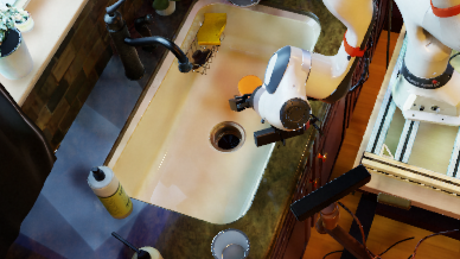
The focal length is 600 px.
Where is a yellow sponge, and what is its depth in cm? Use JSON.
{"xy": [205, 38], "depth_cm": 182.8}
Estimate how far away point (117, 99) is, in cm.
166.8
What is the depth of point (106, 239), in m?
1.48
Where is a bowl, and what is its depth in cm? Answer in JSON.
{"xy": [229, 242], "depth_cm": 145.2}
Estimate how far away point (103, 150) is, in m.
1.59
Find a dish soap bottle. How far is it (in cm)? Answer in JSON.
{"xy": [112, 196], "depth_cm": 138.8}
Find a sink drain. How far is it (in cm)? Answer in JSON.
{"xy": [221, 133], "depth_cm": 190.8}
